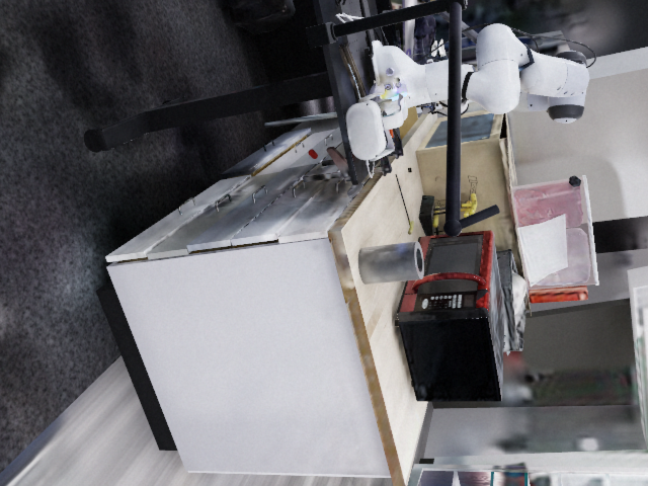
distance from camera to the white equipment located at (x=371, y=107) = 1.58 m.
the microwave located at (x=433, y=339) to the white equipment located at (x=371, y=107) straight line = 0.71 m.
the drawer located at (x=258, y=199) camera range = 2.03 m.
